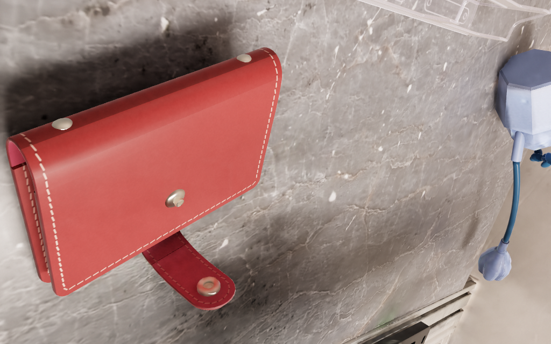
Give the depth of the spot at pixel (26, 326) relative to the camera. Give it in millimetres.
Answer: 209
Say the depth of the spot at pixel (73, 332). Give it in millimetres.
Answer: 230
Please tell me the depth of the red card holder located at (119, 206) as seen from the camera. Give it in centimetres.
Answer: 18.9
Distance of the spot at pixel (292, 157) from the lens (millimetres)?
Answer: 301
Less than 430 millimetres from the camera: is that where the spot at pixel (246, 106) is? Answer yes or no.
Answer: Yes.
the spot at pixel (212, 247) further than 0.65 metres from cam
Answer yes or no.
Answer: No.
